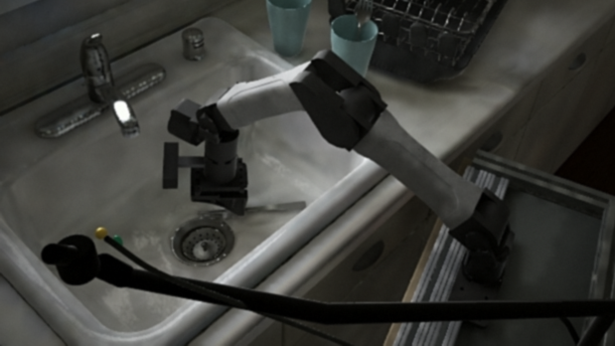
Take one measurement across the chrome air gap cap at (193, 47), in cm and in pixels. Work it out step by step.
Physical span ≈ 6.5 cm
Edge pixels: (193, 27), (193, 60)
Span in pixels = 60 - 27 = 33 px
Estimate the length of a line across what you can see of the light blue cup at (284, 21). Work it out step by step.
Physical span ≈ 7.5 cm
Edge pixels: (269, 21), (307, 21)
Span in pixels = 307 - 269 = 38 px
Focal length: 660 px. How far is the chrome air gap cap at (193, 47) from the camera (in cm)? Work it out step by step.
Depth = focal length · physical span / span in pixels = 660 · 6.5 / 33 = 130.0 cm
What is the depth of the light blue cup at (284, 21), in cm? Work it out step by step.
Depth = focal length · physical span / span in pixels = 660 · 7.5 / 38 = 130.3 cm
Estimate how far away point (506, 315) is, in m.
0.60
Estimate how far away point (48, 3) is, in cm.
117.0
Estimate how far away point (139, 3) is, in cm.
130.9
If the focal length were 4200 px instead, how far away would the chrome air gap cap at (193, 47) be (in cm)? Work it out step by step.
Depth = focal length · physical span / span in pixels = 4200 · 6.5 / 33 = 827.3 cm
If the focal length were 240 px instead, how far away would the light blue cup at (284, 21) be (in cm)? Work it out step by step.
Depth = focal length · physical span / span in pixels = 240 · 7.5 / 38 = 47.4 cm
